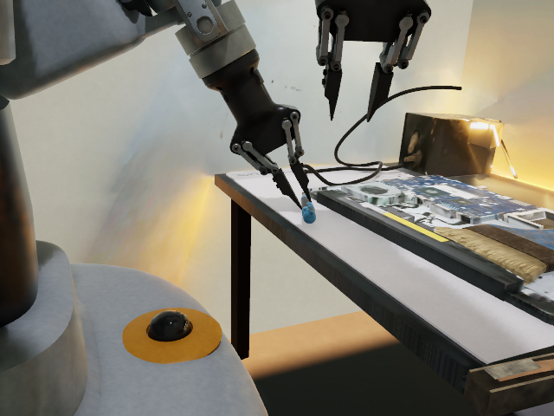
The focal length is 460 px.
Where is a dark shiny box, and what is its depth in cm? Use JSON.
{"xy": [460, 150], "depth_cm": 80.4}
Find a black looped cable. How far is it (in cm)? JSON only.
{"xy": [376, 172], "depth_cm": 77.5}
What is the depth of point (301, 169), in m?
0.564
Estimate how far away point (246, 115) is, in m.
0.524
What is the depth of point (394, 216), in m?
0.541
